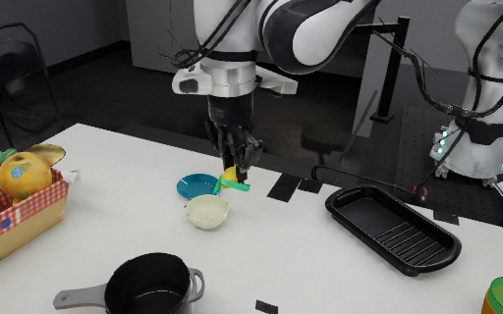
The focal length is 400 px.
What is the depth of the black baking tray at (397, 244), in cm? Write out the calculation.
Actual span ≈ 25.0 cm
Edges: (335, 192), (447, 266)
Span in the image = √((447 − 335)² + (266 − 192)²) = 134 px
Depth = focal length × actual span ÷ span in the image = 400 × 25.0 ÷ 134 = 74.6 cm
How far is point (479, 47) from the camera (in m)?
0.831
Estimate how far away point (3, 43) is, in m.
2.132
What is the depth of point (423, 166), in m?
1.084
